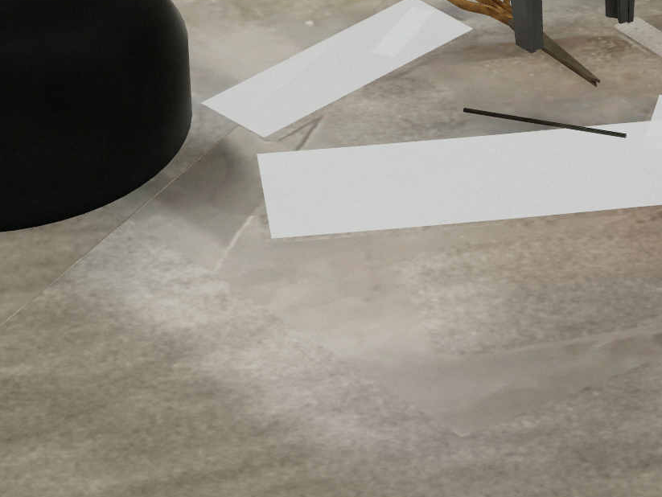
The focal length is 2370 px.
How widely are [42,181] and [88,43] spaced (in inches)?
4.32

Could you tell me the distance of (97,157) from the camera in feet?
5.829

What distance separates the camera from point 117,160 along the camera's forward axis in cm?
179.2

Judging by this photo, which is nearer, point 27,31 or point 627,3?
point 27,31

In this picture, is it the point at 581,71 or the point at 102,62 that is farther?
the point at 581,71

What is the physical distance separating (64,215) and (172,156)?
0.371 ft

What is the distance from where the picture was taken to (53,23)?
1.778 metres

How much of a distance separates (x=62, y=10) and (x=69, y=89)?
0.240 feet

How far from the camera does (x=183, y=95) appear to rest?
1858mm

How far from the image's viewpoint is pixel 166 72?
5.974 ft

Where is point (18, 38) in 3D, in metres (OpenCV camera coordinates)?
(-0.233, -0.157, 1.763)

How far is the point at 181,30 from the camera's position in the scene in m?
1.871

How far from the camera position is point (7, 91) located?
173.5cm

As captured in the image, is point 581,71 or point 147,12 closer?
point 147,12

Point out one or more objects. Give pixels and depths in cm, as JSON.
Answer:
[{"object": "thin black rod", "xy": [600, 130], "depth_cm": 186.4}, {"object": "scissors", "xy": [495, 6], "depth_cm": 202.7}, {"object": "flat white rectangular sheet", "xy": [326, 63], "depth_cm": 196.8}]

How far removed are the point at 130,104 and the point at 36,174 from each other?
0.091 m

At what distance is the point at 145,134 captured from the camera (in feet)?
5.931

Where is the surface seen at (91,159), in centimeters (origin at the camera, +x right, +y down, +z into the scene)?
(-17.9, -6.7, 177.4)
